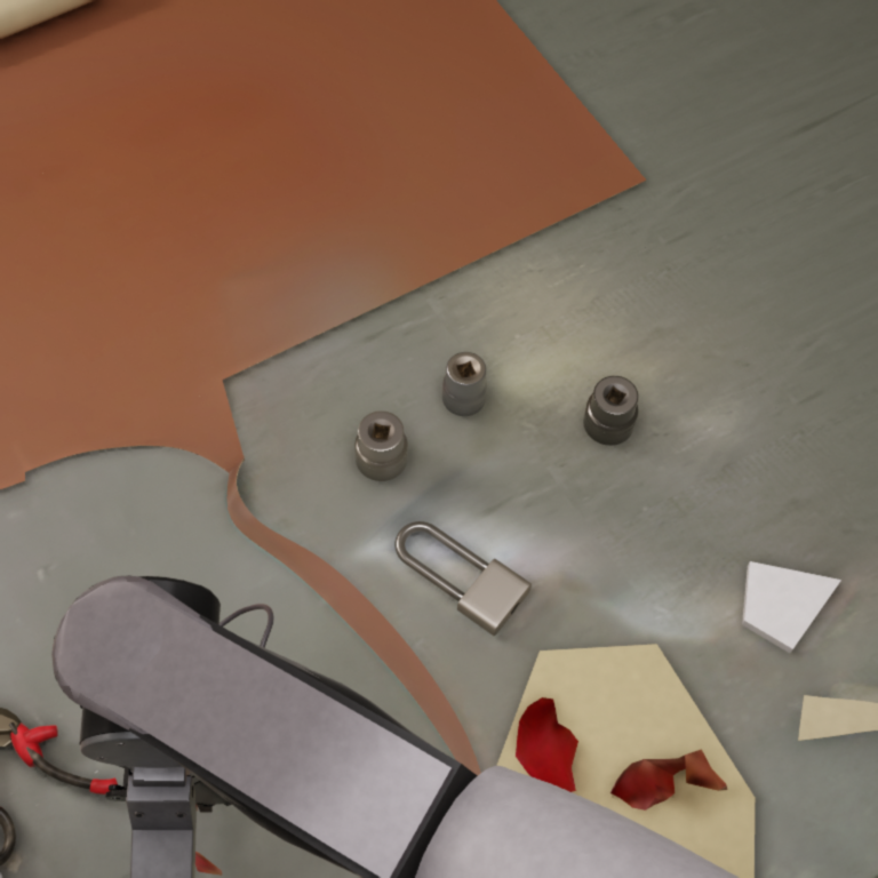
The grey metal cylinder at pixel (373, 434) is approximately 4 centimeters in width.
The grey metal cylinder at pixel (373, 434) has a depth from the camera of 113 centimeters.
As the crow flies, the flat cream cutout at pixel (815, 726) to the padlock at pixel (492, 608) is 25 centimeters.
